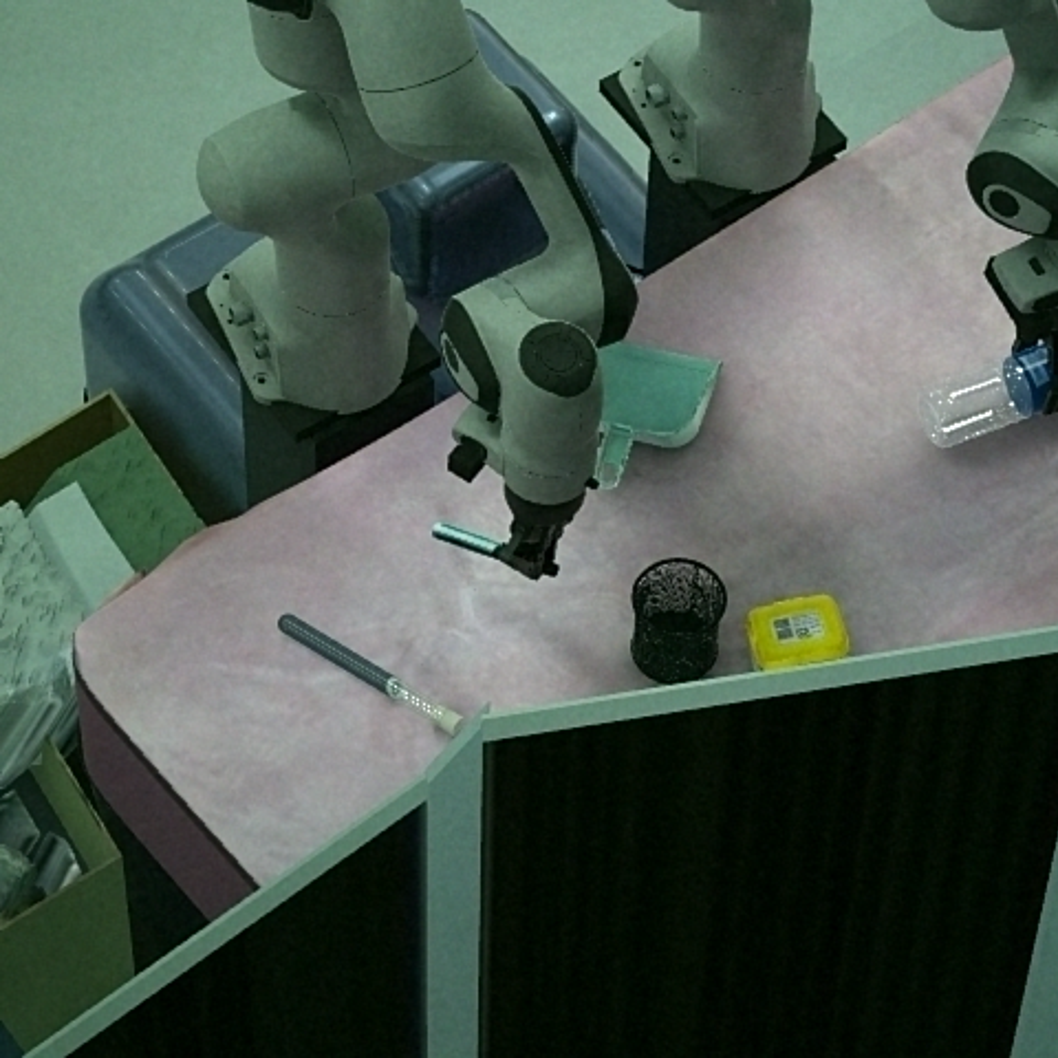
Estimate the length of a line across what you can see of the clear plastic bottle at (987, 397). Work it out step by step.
Real size ≈ 6.2 cm
Opposite edges: (977, 368), (998, 427)
Size in pixels = √((998 - 977)² + (427 - 368)²) = 63 px
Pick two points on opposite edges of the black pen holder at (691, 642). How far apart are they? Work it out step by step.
Real size ≈ 8.1 cm
Opposite edges: (634, 621), (718, 621)
Size in pixels = 718 - 634 = 84 px
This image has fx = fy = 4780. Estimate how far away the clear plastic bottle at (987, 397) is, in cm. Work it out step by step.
Distance = focal length × real size / size in pixels = 4780 × 6.2 / 63 = 470.4 cm
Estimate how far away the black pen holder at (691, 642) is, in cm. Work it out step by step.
Distance = focal length × real size / size in pixels = 4780 × 8.1 / 84 = 460.9 cm
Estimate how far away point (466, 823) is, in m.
3.403
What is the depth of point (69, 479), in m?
5.091
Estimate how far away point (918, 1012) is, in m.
3.860
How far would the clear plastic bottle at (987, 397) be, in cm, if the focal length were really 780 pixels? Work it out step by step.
Distance = focal length × real size / size in pixels = 780 × 6.2 / 63 = 76.8 cm
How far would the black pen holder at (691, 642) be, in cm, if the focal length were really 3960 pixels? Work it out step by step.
Distance = focal length × real size / size in pixels = 3960 × 8.1 / 84 = 381.9 cm
